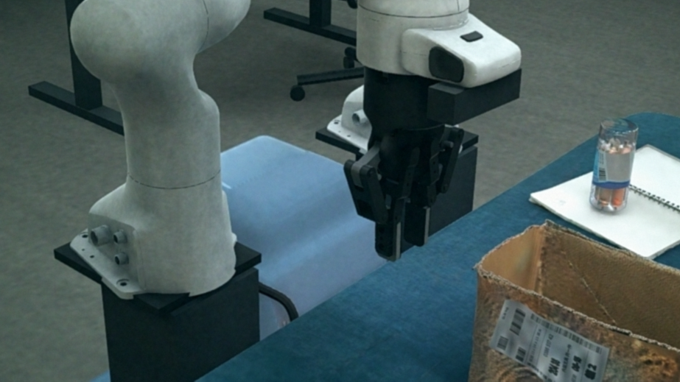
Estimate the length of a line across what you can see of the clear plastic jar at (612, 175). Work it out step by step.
Actual span ≈ 5.2 cm
Edges: (593, 172), (630, 178)
Span in the image = √((630 − 593)² + (178 − 172)²) = 37 px
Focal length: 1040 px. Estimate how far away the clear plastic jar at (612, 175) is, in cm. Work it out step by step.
Distance from the camera = focal length × actual span ÷ span in the image = 1040 × 5.2 ÷ 37 = 146.2 cm
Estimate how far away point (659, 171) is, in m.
1.61
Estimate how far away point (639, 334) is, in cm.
111.1
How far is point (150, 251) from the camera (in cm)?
123.1
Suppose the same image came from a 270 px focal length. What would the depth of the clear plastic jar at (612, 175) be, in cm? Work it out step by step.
Distance from the camera = focal length × actual span ÷ span in the image = 270 × 5.2 ÷ 37 = 37.9 cm
